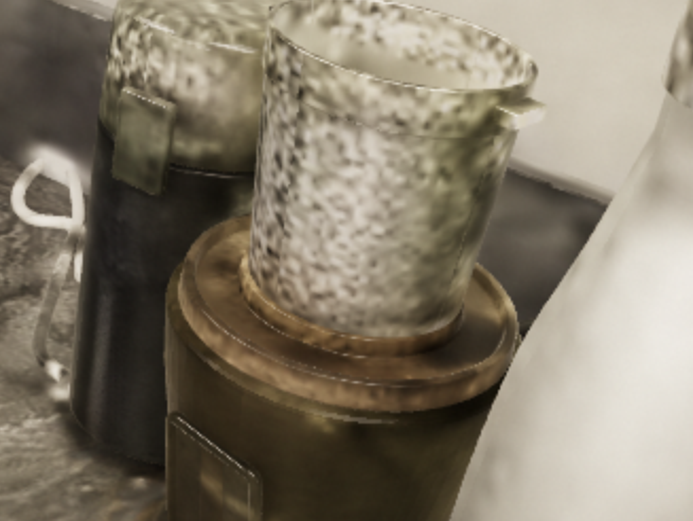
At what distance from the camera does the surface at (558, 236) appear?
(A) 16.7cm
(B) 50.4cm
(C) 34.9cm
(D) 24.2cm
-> B
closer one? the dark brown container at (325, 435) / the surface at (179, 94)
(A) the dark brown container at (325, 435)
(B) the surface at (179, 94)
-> A
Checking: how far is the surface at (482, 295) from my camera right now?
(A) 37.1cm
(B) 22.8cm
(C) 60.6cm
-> A
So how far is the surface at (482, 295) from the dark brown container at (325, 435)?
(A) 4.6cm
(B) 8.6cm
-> B
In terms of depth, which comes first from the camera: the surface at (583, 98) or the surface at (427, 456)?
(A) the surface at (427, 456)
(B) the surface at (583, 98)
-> A
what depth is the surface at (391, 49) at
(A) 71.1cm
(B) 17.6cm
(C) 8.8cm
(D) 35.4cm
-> D
